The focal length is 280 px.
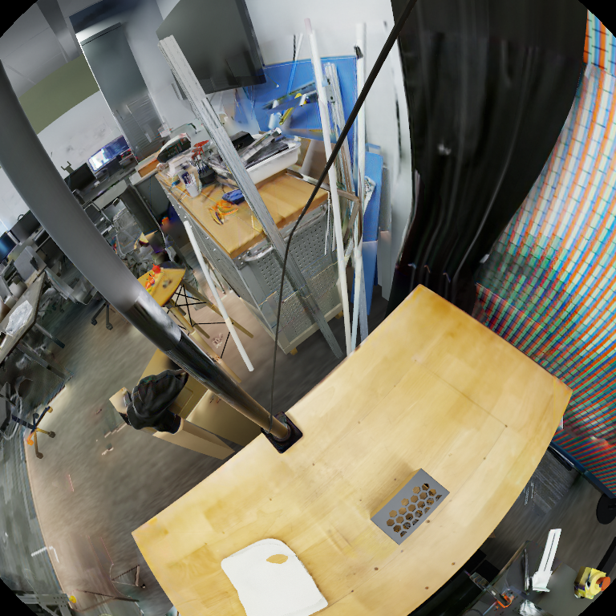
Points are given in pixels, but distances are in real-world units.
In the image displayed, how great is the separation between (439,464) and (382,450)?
0.470ft

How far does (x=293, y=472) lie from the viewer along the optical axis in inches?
23.56

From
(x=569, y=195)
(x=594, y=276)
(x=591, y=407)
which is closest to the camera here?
(x=569, y=195)

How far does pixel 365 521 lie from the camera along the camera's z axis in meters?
0.495

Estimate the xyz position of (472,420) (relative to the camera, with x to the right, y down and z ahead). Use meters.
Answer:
(0.402, 0.276, 0.574)

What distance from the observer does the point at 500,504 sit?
16.97 inches

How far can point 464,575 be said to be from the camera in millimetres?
458

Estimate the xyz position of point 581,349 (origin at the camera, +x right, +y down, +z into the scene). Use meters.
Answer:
(0.936, 0.142, 0.638)

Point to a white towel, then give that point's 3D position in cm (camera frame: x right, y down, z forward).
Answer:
(256,588), at (-12.1, 65.7, 42.0)

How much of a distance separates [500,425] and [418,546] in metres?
0.350

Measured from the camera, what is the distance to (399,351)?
2.406 feet

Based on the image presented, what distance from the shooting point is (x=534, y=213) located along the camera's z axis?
0.572 metres

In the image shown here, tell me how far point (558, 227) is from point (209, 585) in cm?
129.7

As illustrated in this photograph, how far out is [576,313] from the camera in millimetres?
599

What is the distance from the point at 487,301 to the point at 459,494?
0.732 m

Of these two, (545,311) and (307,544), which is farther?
(545,311)

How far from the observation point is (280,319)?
4.735ft

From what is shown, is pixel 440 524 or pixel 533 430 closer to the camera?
pixel 440 524
